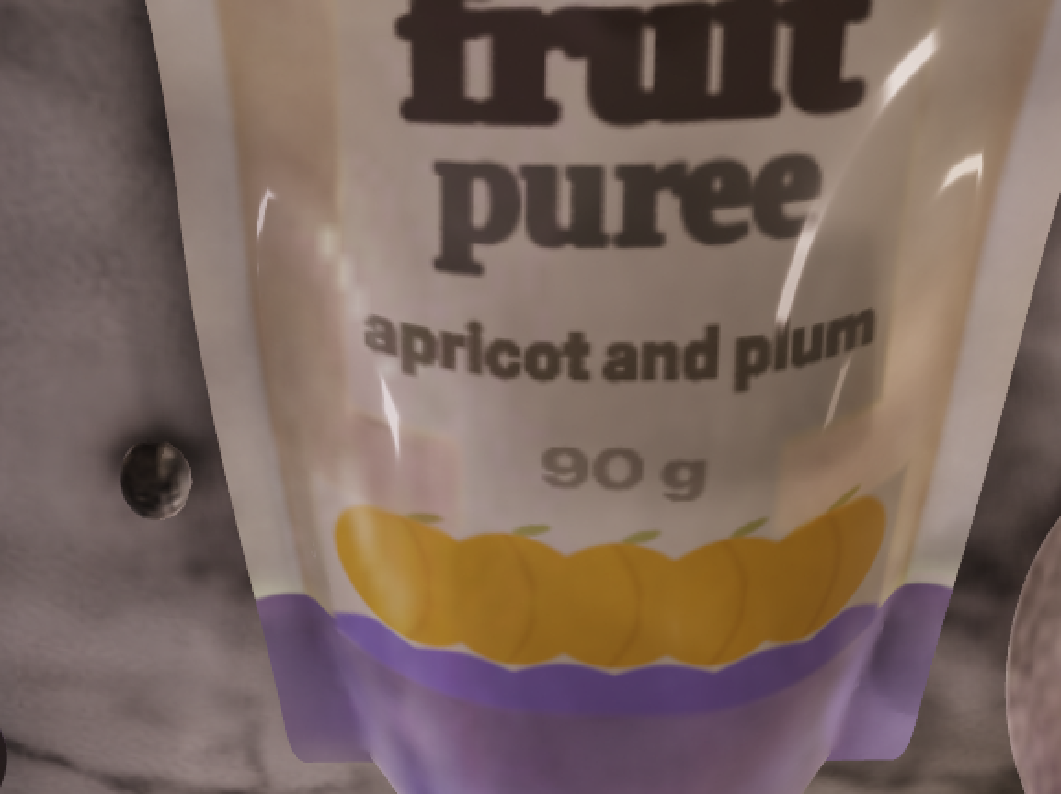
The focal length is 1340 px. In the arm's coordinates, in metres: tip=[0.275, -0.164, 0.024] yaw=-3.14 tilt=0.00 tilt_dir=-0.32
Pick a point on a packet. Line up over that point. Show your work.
Packet: pixel (688, 339)
Spot straight below the gripper: (602, 417)
Gap right in the image ≈ 0.007 m
Gap up in the image ≈ 0.007 m
Image right, in the arm's axes = (cos(yaw), sin(yaw)) = (cos(-3.14), sin(-3.14)) = (-1.000, -0.002)
Image up, in the arm's axes = (-sin(yaw), cos(yaw)) = (0.002, -1.000)
Move = gap right * image right + gap up * image up = 0.007 * (-1.000, -0.002) + 0.007 * (0.002, -1.000) = (-0.007, -0.007) m
Target = tip + move = (0.275, -0.164) + (-0.007, -0.007) = (0.268, -0.171) m
Length of the move = sqrt((-0.007)^2 + (-0.007)^2) = 0.010 m
Lined up to begin with (within 0.02 m)? 0.010 < 0.02, so yes
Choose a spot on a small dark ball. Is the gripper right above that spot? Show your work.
Small dark ball: pixel (155, 476)
Spot straight below the gripper: (602, 417)
Gap right in the image ≈ -0.048 m
Gap up in the image ≈ -0.027 m
Image right, in the arm's axes = (cos(yaw), sin(yaw)) = (cos(-3.14), sin(-3.14)) = (-1.000, -0.002)
Image up, in the arm's axes = (-sin(yaw), cos(yaw)) = (0.002, -1.000)
Move = gap right * image right + gap up * image up = -0.048 * (-1.000, -0.002) + (-0.027) * (0.002, -1.000) = (0.048, 0.027) m
Target = tip + move = (0.275, -0.164) + (0.048, 0.027) = (0.323, -0.137) m
Length of the move = sqrt(0.048^2 + 0.027^2) = 0.055 m
Lined up (within 0.02 m)? 0.055 >= 0.02, so no
